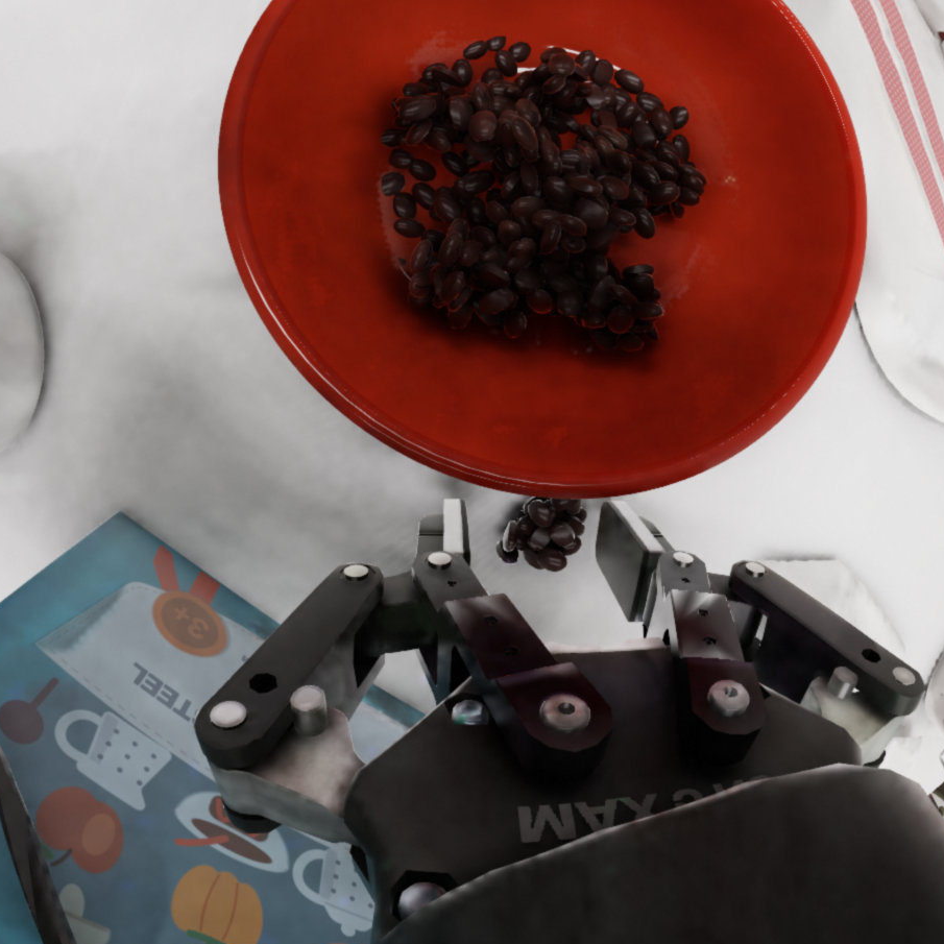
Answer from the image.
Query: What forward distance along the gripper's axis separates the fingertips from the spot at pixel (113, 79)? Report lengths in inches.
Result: The spot at pixel (113, 79) is 1.2 in ahead.
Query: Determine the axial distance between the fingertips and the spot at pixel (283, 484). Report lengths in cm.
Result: 1.8 cm ahead.
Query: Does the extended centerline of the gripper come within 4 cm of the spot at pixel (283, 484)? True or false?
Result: False.
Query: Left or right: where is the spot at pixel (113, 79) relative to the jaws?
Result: Left for the spot at pixel (113, 79).
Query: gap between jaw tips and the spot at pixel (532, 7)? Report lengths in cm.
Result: I'd put it at 16.5 cm.
